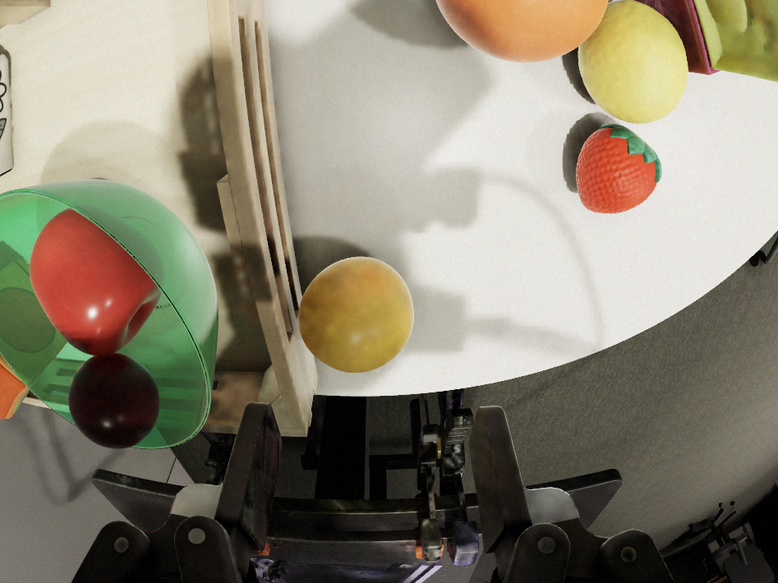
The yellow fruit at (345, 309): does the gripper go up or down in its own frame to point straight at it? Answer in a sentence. For pointing at the yellow fruit at (345, 309), the required vertical shift in the tool frame is down.
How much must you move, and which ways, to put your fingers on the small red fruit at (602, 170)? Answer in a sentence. Shift 10.4 cm to the right, 5.1 cm up and 8.9 cm forward.
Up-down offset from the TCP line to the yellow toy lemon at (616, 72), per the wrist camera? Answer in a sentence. Move 9.7 cm up.
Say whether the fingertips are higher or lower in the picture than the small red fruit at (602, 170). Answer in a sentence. In the picture, the fingertips appear lower than the small red fruit at (602, 170).
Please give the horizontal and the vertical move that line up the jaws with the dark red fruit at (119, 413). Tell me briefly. Just 12.6 cm to the left and 4.3 cm down.
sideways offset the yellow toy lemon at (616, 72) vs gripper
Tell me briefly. 9.9 cm to the right, more or less.
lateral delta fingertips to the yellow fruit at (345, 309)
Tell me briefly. 1.5 cm to the left, more or less.
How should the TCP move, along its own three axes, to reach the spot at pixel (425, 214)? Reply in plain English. To get to the spot at pixel (425, 214): 2.4 cm to the right, 1.2 cm up and 12.1 cm forward.
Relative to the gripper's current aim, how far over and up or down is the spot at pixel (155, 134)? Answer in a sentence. You'd go 11.9 cm to the left and 6.5 cm up.
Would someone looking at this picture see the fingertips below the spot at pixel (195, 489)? No.
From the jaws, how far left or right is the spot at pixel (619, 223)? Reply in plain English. Roughly 14.5 cm to the right for the spot at pixel (619, 223).
